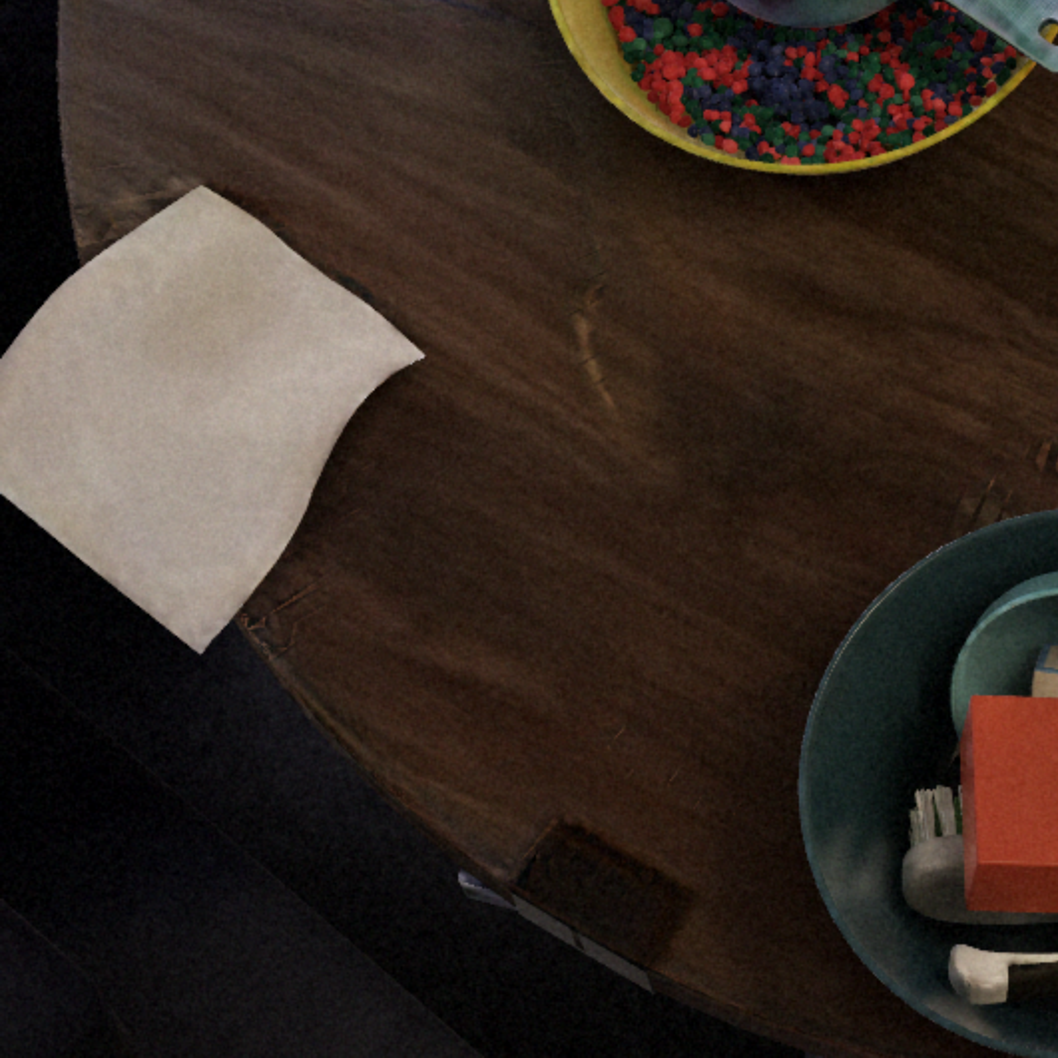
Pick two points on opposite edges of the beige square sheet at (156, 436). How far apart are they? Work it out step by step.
True span ≈ 12.1 cm
Edge pixels: (68, 549), (300, 255)
Span in the image = sqrt((300 - 68)^2 + (549 - 255)^2) = 375 px
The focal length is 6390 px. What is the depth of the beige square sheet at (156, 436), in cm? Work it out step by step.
Depth = focal length * true span / span in the image = 6390 * 12.1 / 375 = 206.2 cm
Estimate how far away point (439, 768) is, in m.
2.02
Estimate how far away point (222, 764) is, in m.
3.16
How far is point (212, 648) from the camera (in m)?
3.18
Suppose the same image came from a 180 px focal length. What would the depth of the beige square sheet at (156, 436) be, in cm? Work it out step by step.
Depth = focal length * true span / span in the image = 180 * 12.1 / 375 = 5.8 cm
